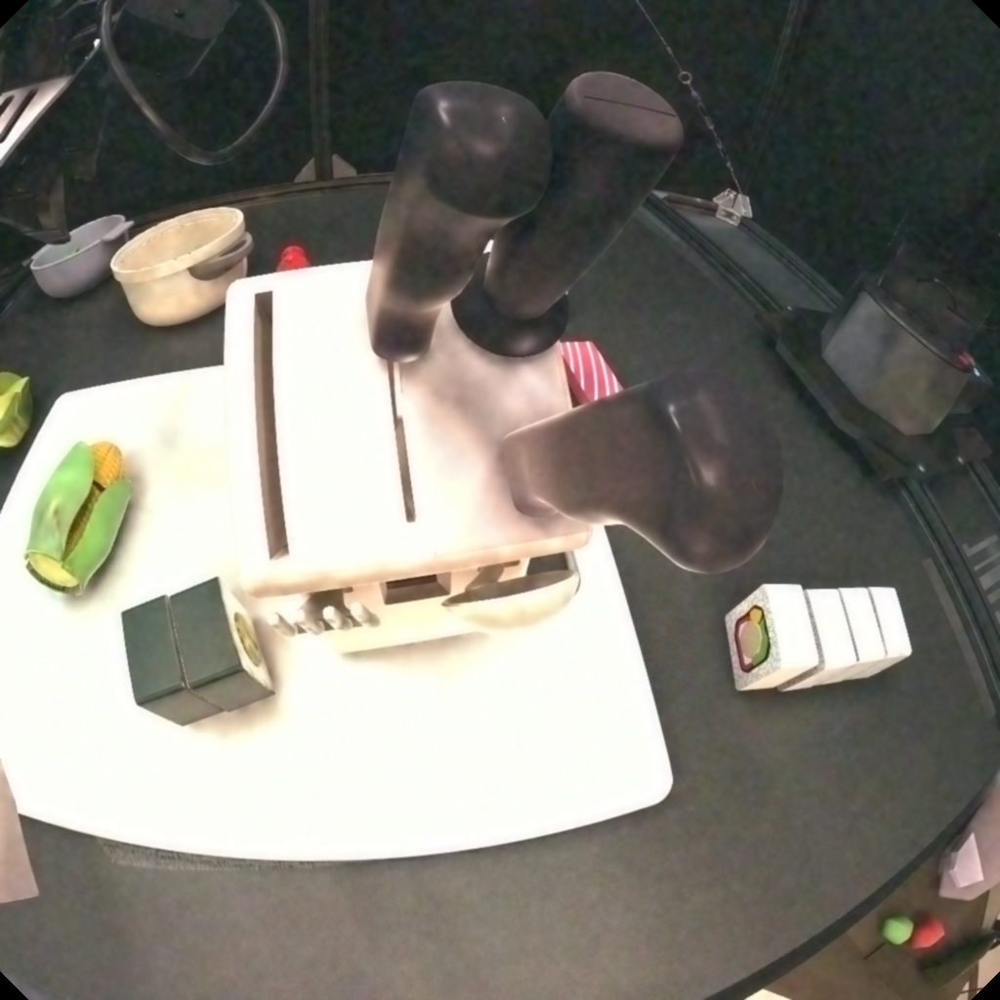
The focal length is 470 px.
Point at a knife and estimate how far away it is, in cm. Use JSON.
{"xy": [682, 468], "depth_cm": 3.4}
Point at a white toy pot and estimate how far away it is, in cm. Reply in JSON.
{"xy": [206, 249], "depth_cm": 25.6}
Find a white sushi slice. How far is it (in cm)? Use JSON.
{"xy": [781, 627], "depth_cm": 16.1}
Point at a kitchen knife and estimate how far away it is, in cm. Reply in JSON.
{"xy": [476, 131], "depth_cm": 3.1}
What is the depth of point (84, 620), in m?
0.154
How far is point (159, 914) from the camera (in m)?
0.096
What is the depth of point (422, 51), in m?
0.362
